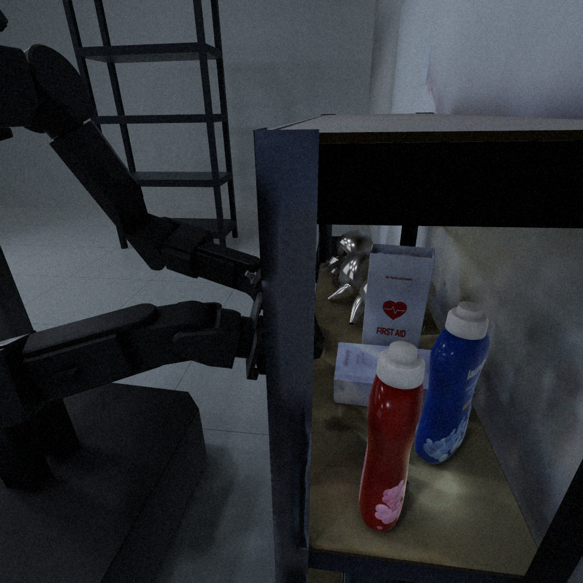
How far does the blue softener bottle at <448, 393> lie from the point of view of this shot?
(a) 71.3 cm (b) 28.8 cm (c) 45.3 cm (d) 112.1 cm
(c) 45.3 cm

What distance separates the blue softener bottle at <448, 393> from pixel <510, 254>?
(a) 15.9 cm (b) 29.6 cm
(b) 29.6 cm

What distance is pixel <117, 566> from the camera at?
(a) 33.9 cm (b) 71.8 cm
(b) 71.8 cm

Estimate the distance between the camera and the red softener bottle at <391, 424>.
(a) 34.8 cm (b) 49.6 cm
(a) 34.8 cm

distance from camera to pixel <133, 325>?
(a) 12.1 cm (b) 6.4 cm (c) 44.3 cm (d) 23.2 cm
(c) 44.3 cm

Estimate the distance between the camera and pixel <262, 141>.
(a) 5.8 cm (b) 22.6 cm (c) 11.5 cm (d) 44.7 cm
(b) 22.6 cm

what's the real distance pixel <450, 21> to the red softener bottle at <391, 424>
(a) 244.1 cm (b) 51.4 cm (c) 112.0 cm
(c) 112.0 cm

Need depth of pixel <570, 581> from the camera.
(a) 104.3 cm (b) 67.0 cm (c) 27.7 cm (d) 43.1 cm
(d) 43.1 cm

